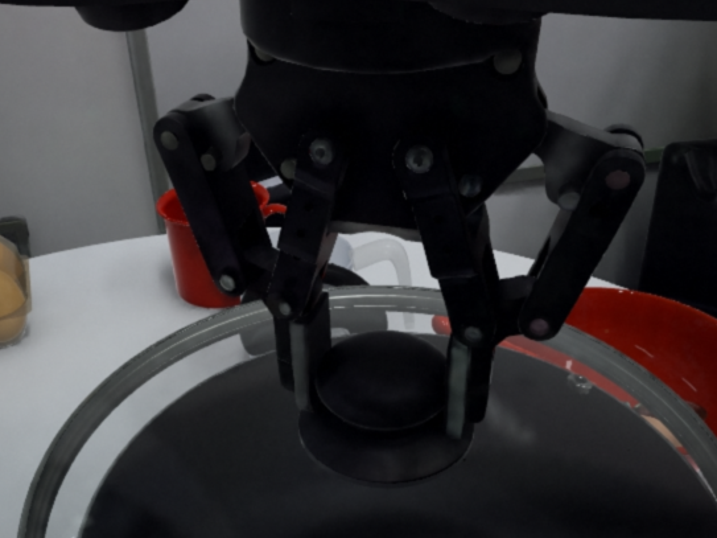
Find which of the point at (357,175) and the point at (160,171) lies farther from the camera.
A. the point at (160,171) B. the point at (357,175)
A. the point at (160,171)

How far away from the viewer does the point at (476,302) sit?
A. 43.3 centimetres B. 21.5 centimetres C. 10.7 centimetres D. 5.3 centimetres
B. 21.5 centimetres

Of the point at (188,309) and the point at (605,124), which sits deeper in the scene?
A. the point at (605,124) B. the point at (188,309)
A. the point at (605,124)

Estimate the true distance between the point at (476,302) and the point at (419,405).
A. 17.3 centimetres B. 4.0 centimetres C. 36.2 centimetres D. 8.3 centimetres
B. 4.0 centimetres

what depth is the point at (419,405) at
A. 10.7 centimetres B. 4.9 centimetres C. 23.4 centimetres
C. 23.4 centimetres

